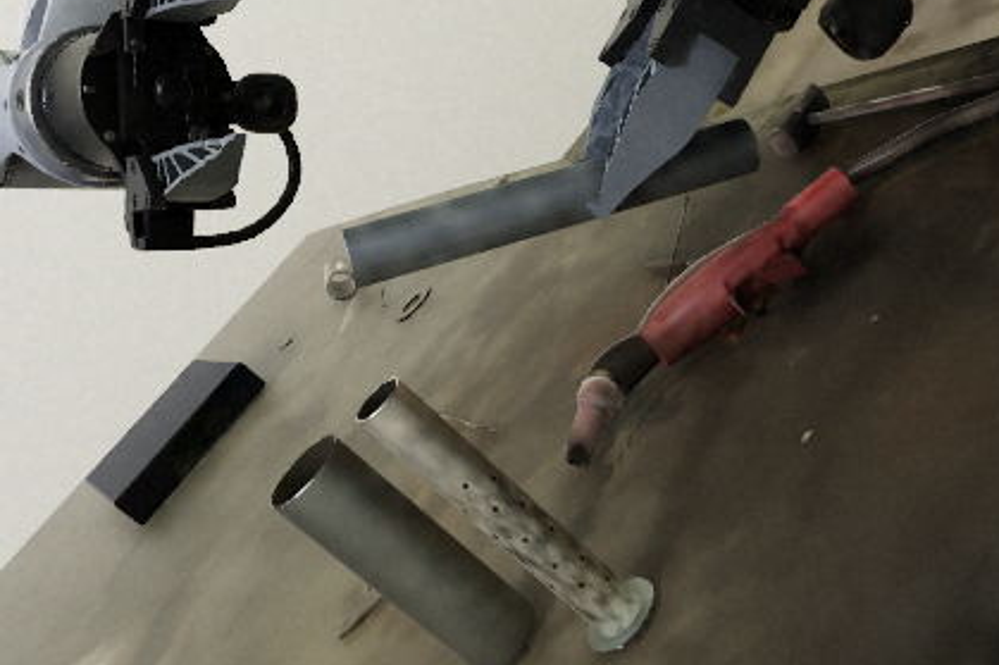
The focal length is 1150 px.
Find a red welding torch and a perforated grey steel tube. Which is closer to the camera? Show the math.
Red welding torch: pixel (709, 294), depth ≈ 61.8 cm
Perforated grey steel tube: pixel (513, 513), depth ≈ 47.0 cm
Compare the depths: 47.0 < 61.8
Answer: perforated grey steel tube
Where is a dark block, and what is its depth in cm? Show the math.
Location: (149, 444)
Endpoints: (112, 504), (236, 362)
Apparent size = √((236 − 112)² + (504 − 362)²) = 189 px
Actual size ≈ 19.2 cm
Depth = focal length × actual size ÷ apparent size = 1150 × 19.2 ÷ 189 = 116.8 cm
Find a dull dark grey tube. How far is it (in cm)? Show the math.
Location: (461, 597)
Endpoints: (293, 462), (519, 655)
Apparent size = √((519 − 293)² + (655 − 462)²) = 297 px
Actual size ≈ 13.8 cm
Depth = focal length × actual size ÷ apparent size = 1150 × 13.8 ÷ 297 = 53.4 cm
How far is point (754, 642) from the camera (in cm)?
43.8
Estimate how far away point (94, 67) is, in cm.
50.2
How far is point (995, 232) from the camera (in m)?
0.524
